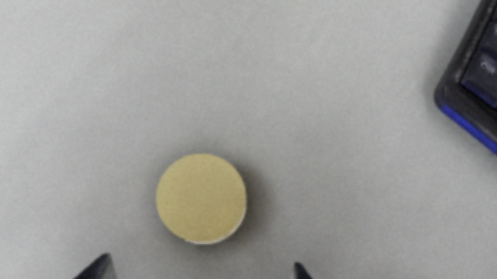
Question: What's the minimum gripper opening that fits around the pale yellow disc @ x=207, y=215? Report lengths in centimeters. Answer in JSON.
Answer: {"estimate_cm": 3.2}

